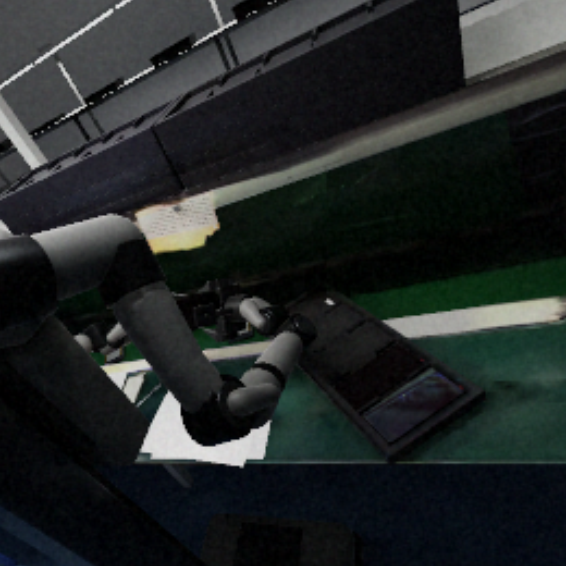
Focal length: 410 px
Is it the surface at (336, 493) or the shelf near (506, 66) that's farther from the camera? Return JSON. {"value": "surface at (336, 493)"}
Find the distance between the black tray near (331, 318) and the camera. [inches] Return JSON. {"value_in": 40.5}
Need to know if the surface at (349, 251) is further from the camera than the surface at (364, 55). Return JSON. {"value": true}
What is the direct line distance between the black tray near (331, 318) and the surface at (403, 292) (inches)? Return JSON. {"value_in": 7.5}
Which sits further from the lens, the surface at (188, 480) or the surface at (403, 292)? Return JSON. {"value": "surface at (188, 480)"}
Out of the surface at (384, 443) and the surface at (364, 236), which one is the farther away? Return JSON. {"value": "surface at (364, 236)"}
